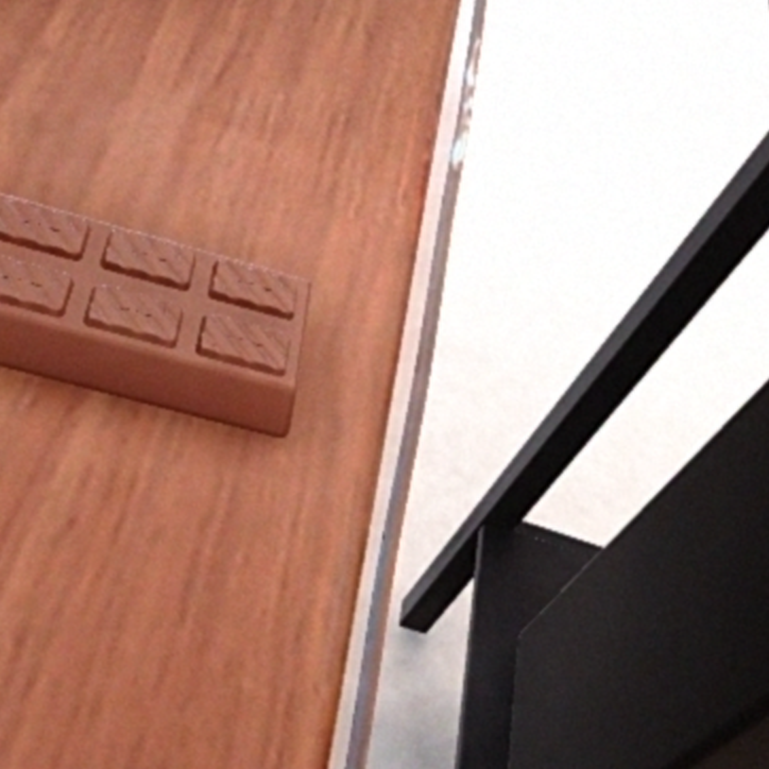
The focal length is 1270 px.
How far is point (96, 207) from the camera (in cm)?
26.0
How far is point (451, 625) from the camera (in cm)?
105.8
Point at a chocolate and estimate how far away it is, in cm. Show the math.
Location: (177, 345)
Edge pixels: (108, 392), (148, 236)
Apparent span = sqrt((148 - 108)**2 + (392 - 236)**2) = 161 px
Actual span ~ 3.1 cm
Distance from the camera = focal length * actual span / apparent span = 1270 * 3.1 / 161 = 24.5 cm
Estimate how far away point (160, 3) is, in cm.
30.7
